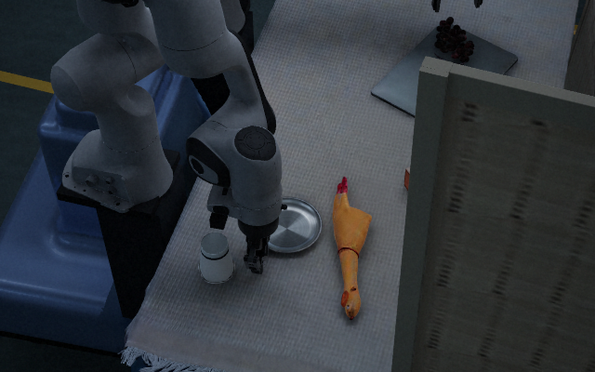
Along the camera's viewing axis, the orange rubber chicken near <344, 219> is 199 centimetres out.
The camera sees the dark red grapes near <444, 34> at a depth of 231 centimetres.
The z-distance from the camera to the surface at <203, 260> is 193 centimetres.
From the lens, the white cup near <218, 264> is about 192 centimetres away.
